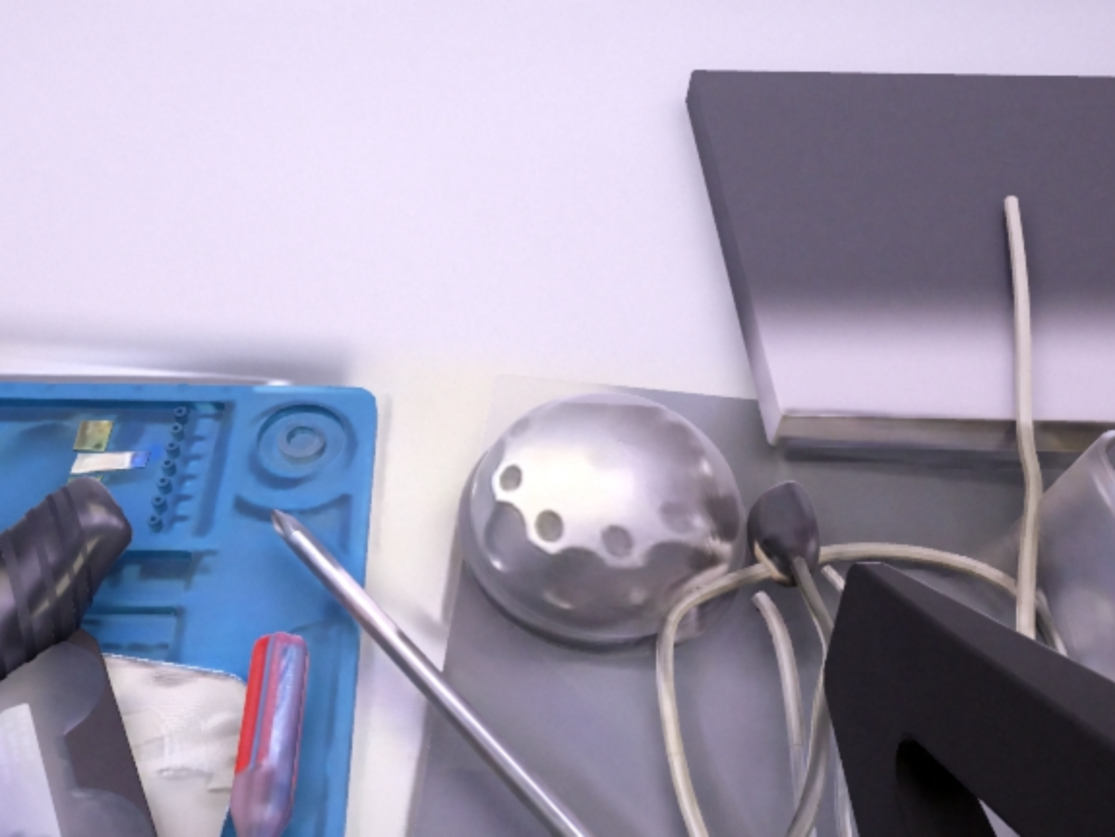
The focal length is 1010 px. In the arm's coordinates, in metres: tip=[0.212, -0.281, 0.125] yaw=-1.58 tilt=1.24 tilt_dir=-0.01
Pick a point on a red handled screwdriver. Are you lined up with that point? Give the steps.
Red handled screwdriver: at (277, 744)
Going straight down, the gripper lands: below the image
Gap right in the image ≈ -0.033 m
Gap up in the image ≈ 0.056 m
Image right, in the arm's axes = (cos(yaw), sin(yaw)) = (cos(-1.58), sin(-1.58)) = (-0.009, -1.000)
Image up, in the arm's axes = (-sin(yaw), cos(yaw)) = (1.000, -0.009)
Move = gap right × image right + gap up × image up = -0.033 × (-0.009, -1.000) + 0.056 × (1.000, -0.009) = (0.056, 0.032) m
New position = tip + move = (0.212, -0.281) + (0.056, 0.032) = (0.268, -0.249) m
Length of the move = √(0.056² + 0.032²) = 0.064 m
Lined up (within 0.02 m)? 0.064 ≥ 0.02, so no
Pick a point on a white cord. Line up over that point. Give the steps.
White cord: at (1024, 586)
Going straight down, the gripper lands: below the image
Gap right in the image ≈ 0.171 m
Gap up in the image ≈ 0.103 m
Image right, in the arm's axes = (cos(yaw), sin(yaw)) = (cos(-1.58), sin(-1.58)) = (-0.009, -1.000)
Image up, in the arm's axes = (-sin(yaw), cos(yaw)) = (1.000, -0.009)
Move = gap right × image right + gap up × image up = 0.171 × (-0.009, -1.000) + 0.103 × (1.000, -0.009) = (0.101, -0.172) m
New position = tip + move = (0.212, -0.281) + (0.101, -0.172) = (0.313, -0.453) m
Length of the move = √(0.101² + (-0.172)²) = 0.199 m
Lined up to begin with (within 0.02 m)? 0.199 ≥ 0.02, so no
